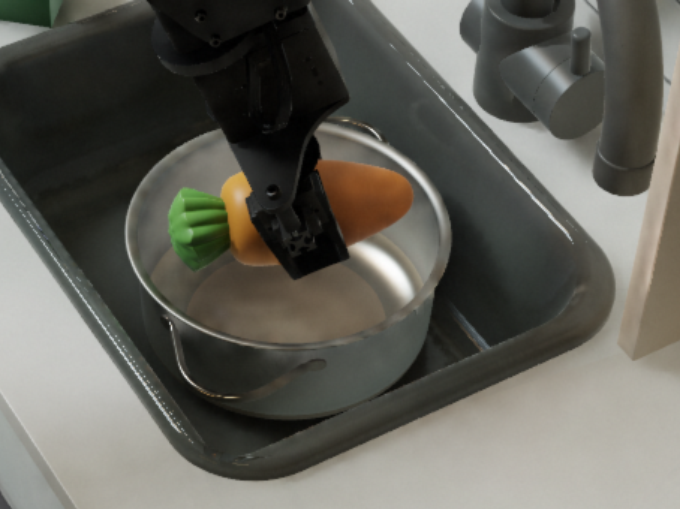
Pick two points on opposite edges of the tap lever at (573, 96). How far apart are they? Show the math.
True span ≈ 3.4 cm
Edges: (552, 134), (598, 56)
Apparent span = sqrt((598 - 552)^2 + (134 - 56)^2) = 91 px
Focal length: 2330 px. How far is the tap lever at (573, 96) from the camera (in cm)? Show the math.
Depth = focal length * true span / apparent span = 2330 * 3.4 / 91 = 87.1 cm
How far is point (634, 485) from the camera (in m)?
0.782
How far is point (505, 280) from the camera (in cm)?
89.1
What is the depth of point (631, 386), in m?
0.812
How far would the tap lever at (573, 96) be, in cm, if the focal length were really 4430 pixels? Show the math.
Depth = focal length * true span / apparent span = 4430 * 3.4 / 91 = 165.5 cm
